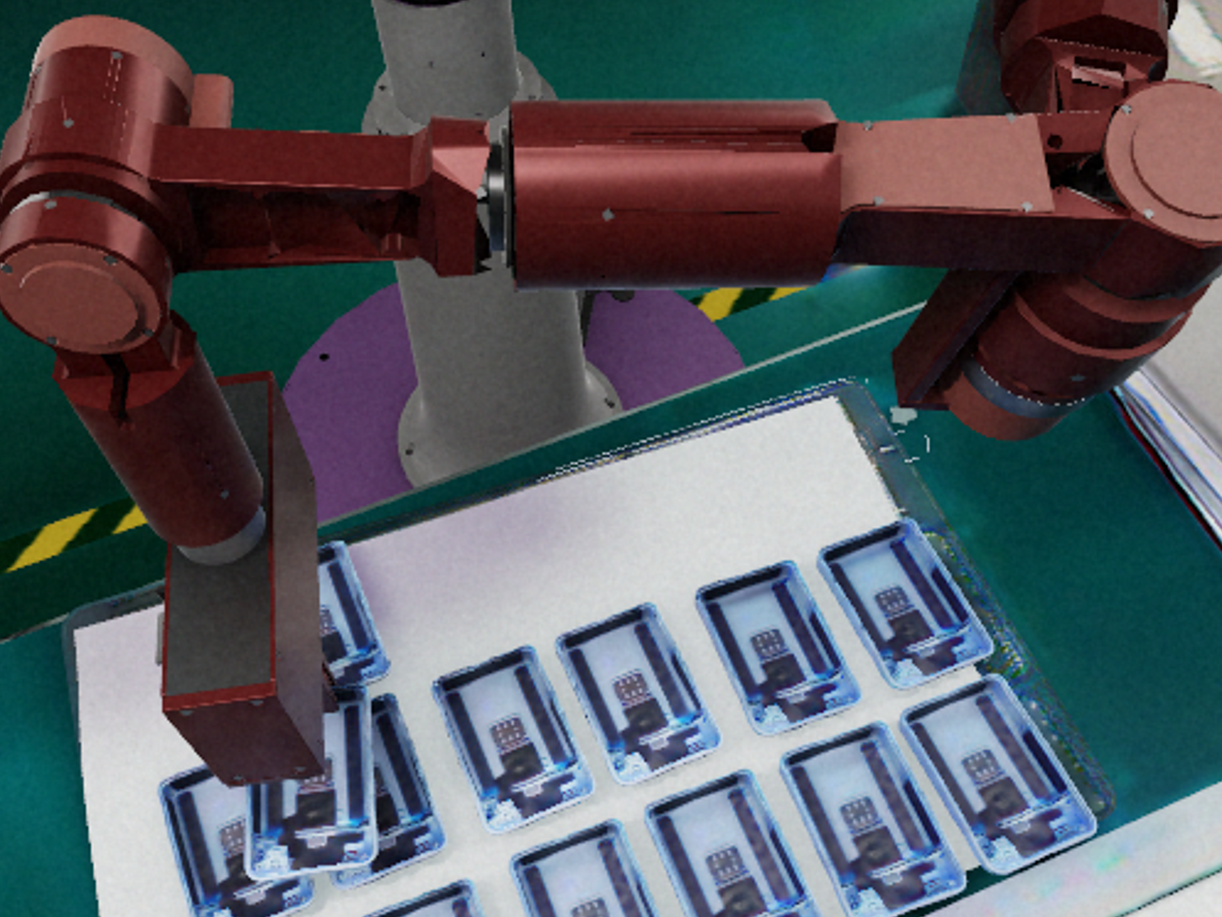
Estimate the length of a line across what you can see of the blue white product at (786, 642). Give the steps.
True size ≈ 6.7 cm
Edges: (725, 671), (828, 623)
Size in the image = sqrt((828 - 725)^2 + (671 - 623)^2) = 114 px
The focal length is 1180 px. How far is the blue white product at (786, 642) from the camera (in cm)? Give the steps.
Distance from the camera = focal length * true size / size in the image = 1180 * 6.7 / 114 = 69.4 cm
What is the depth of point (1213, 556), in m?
0.709
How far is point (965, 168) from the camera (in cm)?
38.6
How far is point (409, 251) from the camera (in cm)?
39.4
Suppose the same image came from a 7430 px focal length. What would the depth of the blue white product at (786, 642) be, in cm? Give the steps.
Distance from the camera = focal length * true size / size in the image = 7430 * 6.7 / 114 = 436.7 cm
